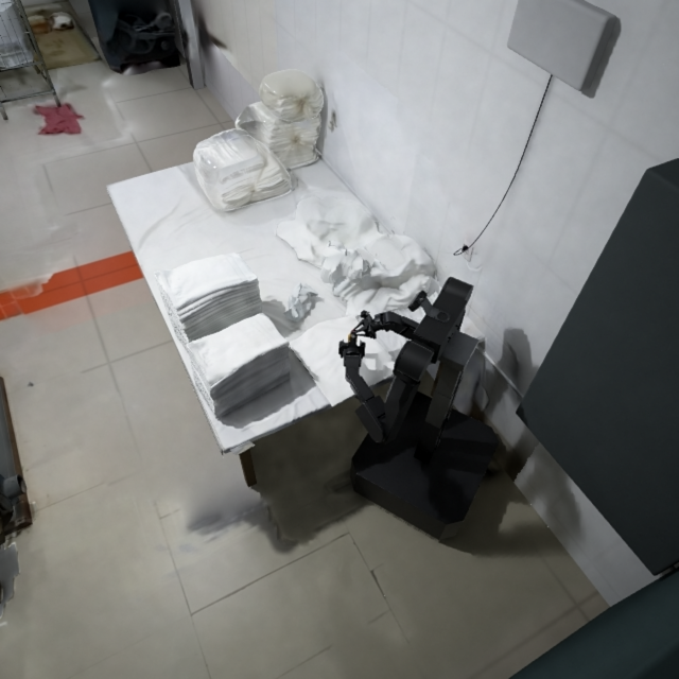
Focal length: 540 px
Question: For the crumpled cloth at <303, 301> and pixel <197, 156>, whose distance to the camera is larger?
Answer: Pixel <197, 156>.

Question: Quick one: depth of the crumpled white towel at <347, 263>?
Answer: 2.68 m.

Question: what depth is pixel <31, 601> at
Answer: 2.46 m.

Question: How far away from the viewer does pixel <592, 34> sit?
Answer: 1.55 m.

Question: What's the distance from my viewpoint to pixel <293, 589>?
Answer: 2.53 m.

Question: how far apart the crumpled cloth at <303, 301> and the crumpled white towel at <347, 263>
Answer: 0.29 m.

Question: At what distance from the camera does pixel <603, 270> appear?
Answer: 1.62 m.

Question: Find the depth of pixel <551, 109>.
Answer: 1.83 m.

